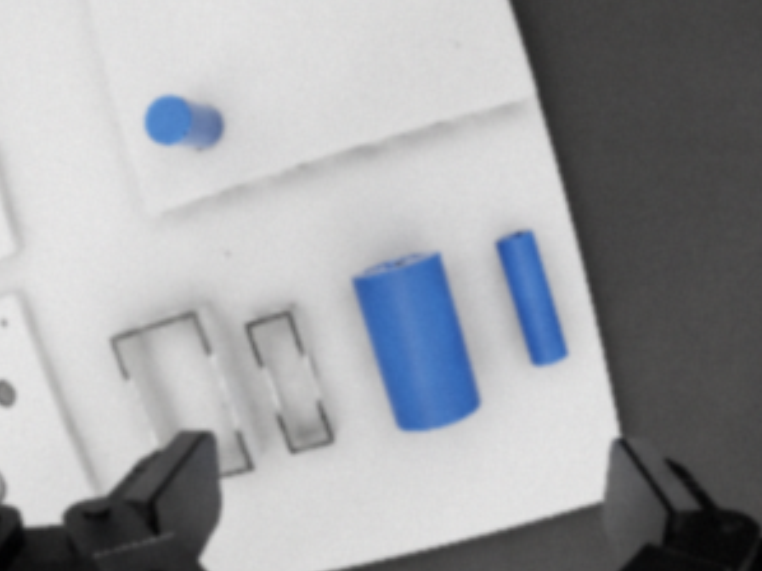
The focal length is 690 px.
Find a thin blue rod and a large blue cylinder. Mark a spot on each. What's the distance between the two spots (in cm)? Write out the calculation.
Thin blue rod: pixel (549, 335), depth: about 25.1 cm
Large blue cylinder: pixel (403, 286), depth: about 22.9 cm
Offset in the image plane: about 5.6 cm
Depth offset = 25.1 - 22.9 = 2.2 cm
Straight-line distance = sqrt(offset in the image plane^2 + depth offset^2) = sqrt(5.6^2 + 2.2^2) = 6.0 cm
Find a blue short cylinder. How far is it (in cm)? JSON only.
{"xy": [192, 118], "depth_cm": 20.2}
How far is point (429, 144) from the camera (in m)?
0.25
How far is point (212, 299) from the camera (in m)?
0.26
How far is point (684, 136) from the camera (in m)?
0.25
